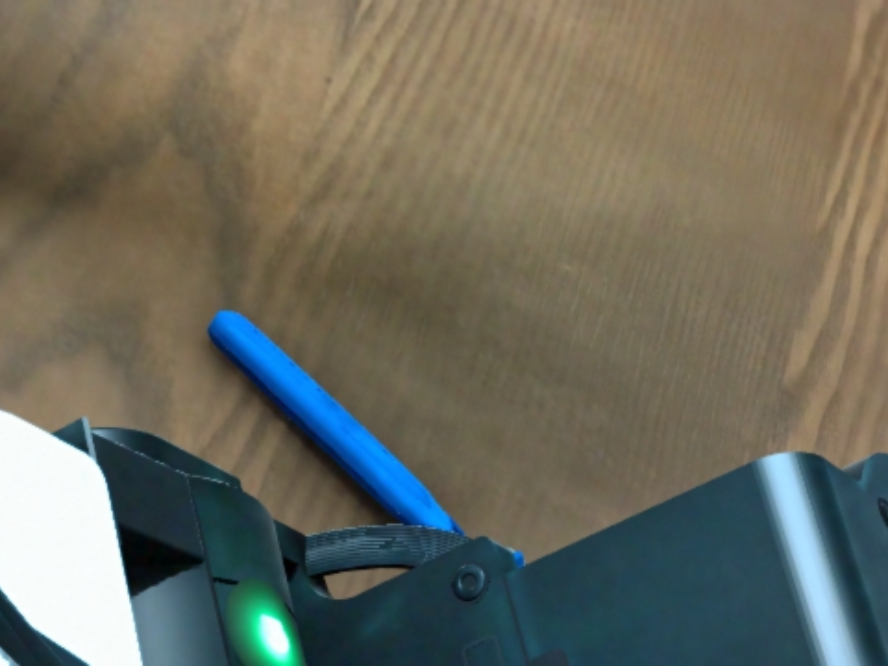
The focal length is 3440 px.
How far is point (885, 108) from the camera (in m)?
1.251
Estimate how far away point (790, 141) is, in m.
1.208
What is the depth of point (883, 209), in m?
1.218
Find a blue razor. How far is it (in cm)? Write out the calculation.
Position in the image: (295, 382)
Edge pixels: (320, 446), (350, 414)
Span in the image = sqrt((350 - 320)^2 + (446 - 414)^2) = 44 px
Real span ≈ 1.3 cm
Distance from the camera = focal length * real span / span in the image = 3440 * 1.3 / 44 = 101.6 cm
